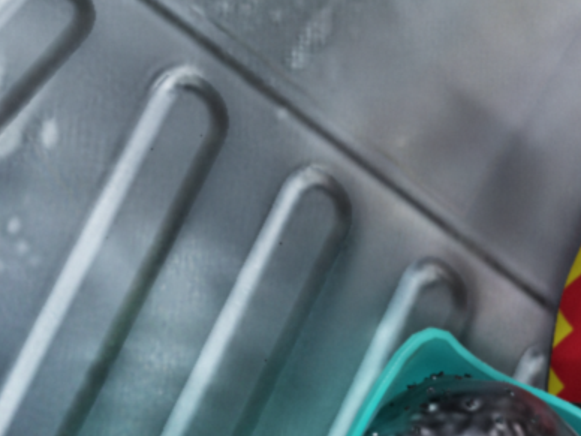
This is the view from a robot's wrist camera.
300 millimeters — is pixel (470, 345) closer than that to the camera? No.
Give the depth of pixel (108, 84) relative to the camera. Answer in a sentence. The distance from the camera to pixel (108, 84) is 373 millimeters.
Say the depth of pixel (23, 349). Answer in a sentence. The depth at pixel (23, 349) is 361 millimeters.
Depth reading at pixel (345, 424)? Answer in a sentence. Pixel (345, 424) appears at a camera distance of 394 millimeters.
